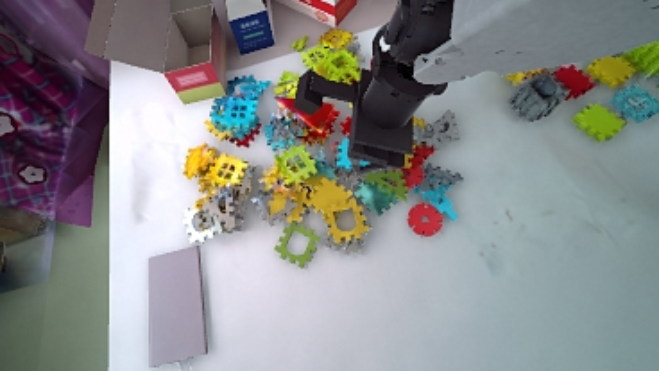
### Looking at the flat rectangular slab located at (187, 310), how wide is it?
roughly 7.2 centimetres

### Checking: how far is the flat rectangular slab located at (187, 310) from my camera right now?
roughly 44.7 centimetres

### The flat rectangular slab located at (187, 310) is how far from the green window tile located at (296, 174)?
roughly 22.0 centimetres

